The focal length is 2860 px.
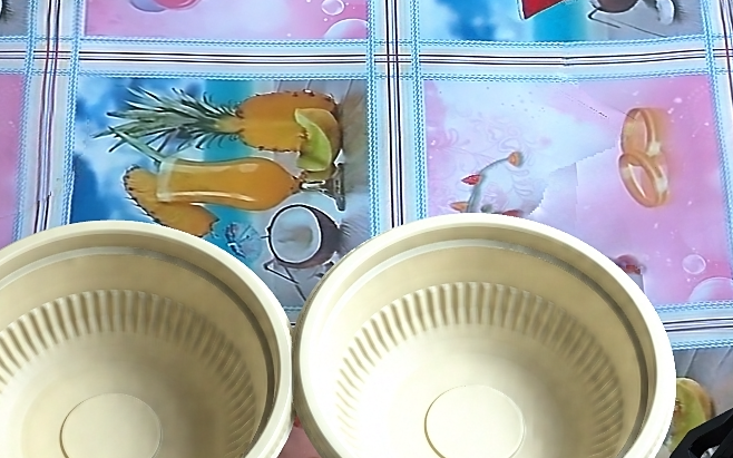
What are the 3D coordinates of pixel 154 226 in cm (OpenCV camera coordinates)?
(-8.6, -0.1, 115.8)

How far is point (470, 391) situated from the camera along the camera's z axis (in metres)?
1.17

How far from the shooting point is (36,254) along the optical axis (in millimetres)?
1155

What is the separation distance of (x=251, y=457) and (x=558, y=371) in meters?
0.15

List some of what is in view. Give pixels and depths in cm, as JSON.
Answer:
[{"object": "cream bowl", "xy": [580, 348], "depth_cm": 116.9}]

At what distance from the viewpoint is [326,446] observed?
1095mm

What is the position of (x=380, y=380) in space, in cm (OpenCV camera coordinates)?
(0.6, 6.2, 116.8)

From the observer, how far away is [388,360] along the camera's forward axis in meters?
1.17

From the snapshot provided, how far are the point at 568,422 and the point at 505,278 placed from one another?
0.215 ft

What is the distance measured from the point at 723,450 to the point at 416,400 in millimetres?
233

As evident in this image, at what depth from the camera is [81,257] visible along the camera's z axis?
45.71 inches

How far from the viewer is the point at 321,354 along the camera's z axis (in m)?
1.13

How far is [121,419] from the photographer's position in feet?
3.80

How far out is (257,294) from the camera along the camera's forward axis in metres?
1.14

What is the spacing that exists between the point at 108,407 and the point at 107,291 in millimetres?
48
